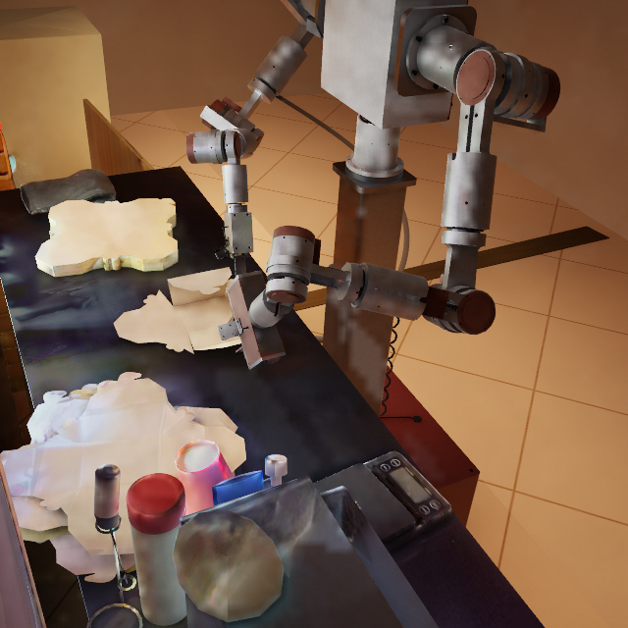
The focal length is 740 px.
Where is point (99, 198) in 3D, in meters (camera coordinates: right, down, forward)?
(-0.561, -0.302, 1.935)

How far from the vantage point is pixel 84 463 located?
3.754 ft

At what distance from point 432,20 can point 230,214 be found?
0.540 metres

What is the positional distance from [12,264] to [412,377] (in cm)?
172.5

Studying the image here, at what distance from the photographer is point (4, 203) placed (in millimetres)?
1906

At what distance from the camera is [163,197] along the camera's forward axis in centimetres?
198.0

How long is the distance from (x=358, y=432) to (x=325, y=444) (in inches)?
2.65

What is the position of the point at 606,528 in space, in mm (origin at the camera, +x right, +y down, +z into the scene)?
(945, 691, 2384)

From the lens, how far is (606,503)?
2470 mm

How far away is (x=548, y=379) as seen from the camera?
2999mm

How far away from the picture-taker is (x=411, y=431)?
7.384ft

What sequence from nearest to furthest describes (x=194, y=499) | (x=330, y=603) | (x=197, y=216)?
(x=330, y=603) → (x=194, y=499) → (x=197, y=216)

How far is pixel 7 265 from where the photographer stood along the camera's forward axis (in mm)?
1663

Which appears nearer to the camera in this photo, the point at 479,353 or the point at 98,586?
the point at 98,586

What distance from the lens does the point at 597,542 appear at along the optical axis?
2.337 meters

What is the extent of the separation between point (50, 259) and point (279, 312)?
725mm

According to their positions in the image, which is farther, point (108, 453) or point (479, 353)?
point (479, 353)

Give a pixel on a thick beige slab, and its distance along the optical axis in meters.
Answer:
[126, 232], 1.739 meters
